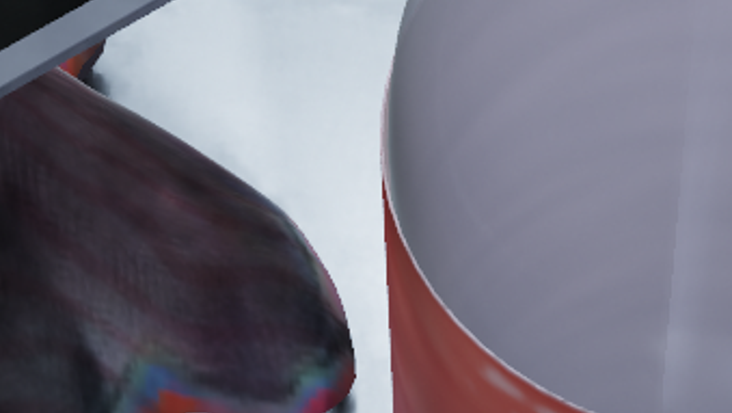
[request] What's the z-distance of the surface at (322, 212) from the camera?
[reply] approximately 635mm
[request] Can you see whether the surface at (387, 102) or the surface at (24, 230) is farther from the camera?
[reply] the surface at (24, 230)
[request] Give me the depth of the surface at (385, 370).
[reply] approximately 618mm
